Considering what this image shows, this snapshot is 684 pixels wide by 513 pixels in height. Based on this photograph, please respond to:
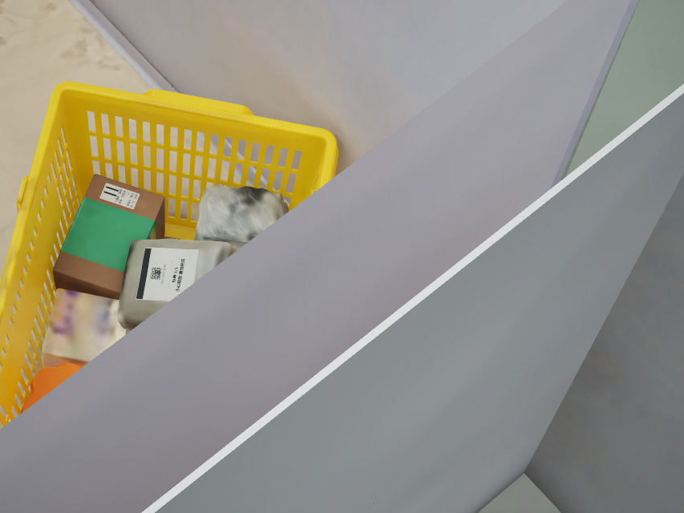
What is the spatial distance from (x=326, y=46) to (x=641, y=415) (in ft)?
1.626

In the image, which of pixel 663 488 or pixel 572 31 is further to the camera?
pixel 663 488

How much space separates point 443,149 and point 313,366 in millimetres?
284

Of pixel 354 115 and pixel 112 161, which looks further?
pixel 112 161

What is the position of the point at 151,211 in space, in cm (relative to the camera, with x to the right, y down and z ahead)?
(-21.7, -5.2, 218.1)

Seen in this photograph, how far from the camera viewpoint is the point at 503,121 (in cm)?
145.0

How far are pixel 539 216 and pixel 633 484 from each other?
76.2 centimetres

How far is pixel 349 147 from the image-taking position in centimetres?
209.6

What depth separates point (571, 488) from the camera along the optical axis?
211.7cm

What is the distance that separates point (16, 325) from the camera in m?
2.033

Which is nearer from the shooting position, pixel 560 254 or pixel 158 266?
pixel 560 254

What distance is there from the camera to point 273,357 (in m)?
1.487

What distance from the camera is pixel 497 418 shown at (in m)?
1.782

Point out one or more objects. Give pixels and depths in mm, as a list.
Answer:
- yellow plastic basket (224,121): 2089 mm

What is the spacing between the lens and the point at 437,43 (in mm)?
1764

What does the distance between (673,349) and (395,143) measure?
0.522 m

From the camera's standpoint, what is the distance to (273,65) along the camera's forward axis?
6.952 ft

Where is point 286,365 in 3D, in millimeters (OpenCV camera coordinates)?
(-44, 87, 1530)
